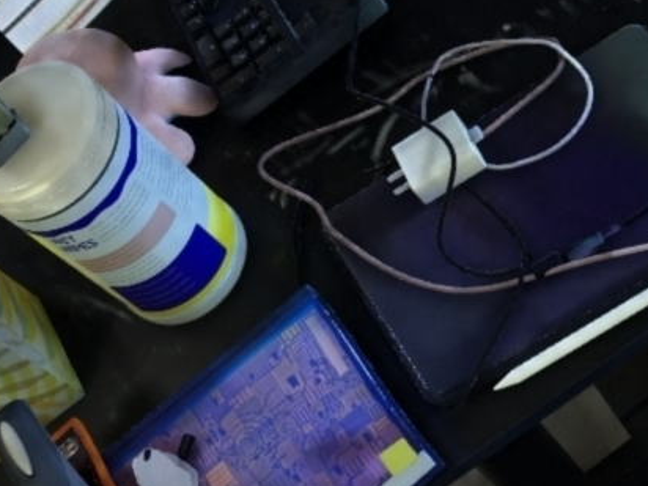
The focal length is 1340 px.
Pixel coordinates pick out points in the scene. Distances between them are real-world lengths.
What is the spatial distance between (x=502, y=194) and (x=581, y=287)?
0.310ft

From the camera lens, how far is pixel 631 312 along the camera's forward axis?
0.854m

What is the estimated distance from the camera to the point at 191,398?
0.913m

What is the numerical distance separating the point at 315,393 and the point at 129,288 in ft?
0.552

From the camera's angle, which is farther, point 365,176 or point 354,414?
point 365,176

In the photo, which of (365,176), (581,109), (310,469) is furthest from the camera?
(365,176)

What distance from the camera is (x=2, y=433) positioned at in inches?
33.99

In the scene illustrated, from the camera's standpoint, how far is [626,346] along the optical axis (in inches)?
33.58

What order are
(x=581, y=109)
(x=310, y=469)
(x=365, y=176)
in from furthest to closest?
(x=365, y=176) > (x=581, y=109) > (x=310, y=469)

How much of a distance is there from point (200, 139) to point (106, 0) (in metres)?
0.208

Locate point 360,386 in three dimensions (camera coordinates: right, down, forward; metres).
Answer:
(0.024, 0.092, 0.863)

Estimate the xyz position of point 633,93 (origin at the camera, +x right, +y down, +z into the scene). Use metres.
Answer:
(0.212, -0.102, 0.917)

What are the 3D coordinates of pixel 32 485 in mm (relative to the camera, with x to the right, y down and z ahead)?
(-185, 154, 847)

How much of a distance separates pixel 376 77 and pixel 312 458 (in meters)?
0.327

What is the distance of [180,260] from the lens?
0.946 m

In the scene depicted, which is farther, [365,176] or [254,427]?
[365,176]

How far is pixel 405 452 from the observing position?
2.714ft

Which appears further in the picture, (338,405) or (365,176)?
(365,176)

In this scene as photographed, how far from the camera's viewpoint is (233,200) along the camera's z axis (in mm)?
1042

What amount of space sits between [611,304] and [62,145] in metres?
0.365

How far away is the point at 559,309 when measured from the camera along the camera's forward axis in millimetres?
869

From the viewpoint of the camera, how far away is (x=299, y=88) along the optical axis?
1.064m

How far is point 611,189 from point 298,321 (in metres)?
0.227
